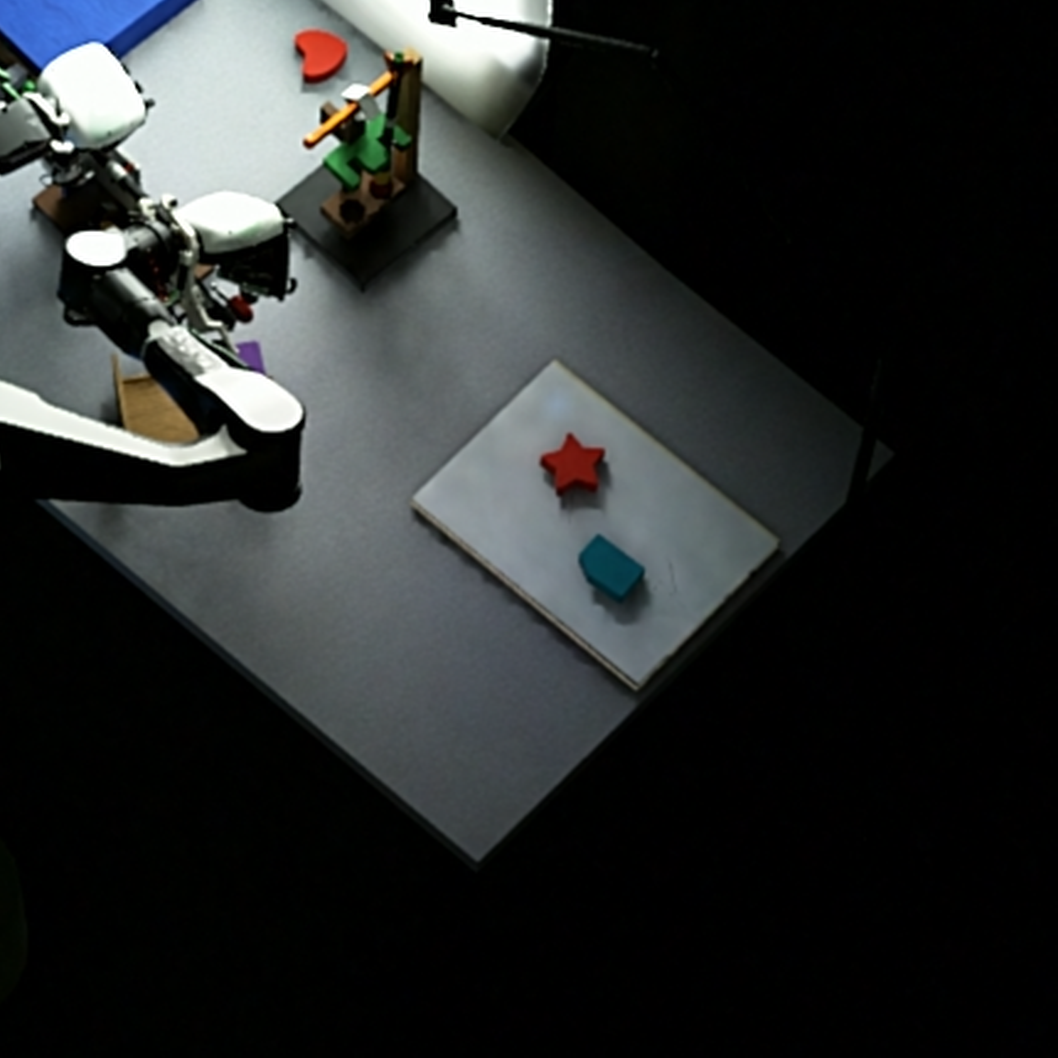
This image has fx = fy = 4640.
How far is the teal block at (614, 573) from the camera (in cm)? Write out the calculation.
True span ~ 6.2 cm
Edge pixels: (583, 550), (634, 589)
Apparent span = sqrt((634 - 583)**2 + (589 - 550)**2) = 64 px
Distance from the camera = focal length * true span / apparent span = 4640 * 6.2 / 64 = 449.5 cm
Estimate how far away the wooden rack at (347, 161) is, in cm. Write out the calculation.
True span ~ 6.4 cm
Edge pixels: (322, 160), (388, 164)
Apparent span = sqrt((388 - 322)**2 + (164 - 160)**2) = 66 px
Distance from the camera = focal length * true span / apparent span = 4640 * 6.4 / 66 = 449.9 cm
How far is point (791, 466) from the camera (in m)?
4.498
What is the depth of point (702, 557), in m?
4.441
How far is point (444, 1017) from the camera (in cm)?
479.3
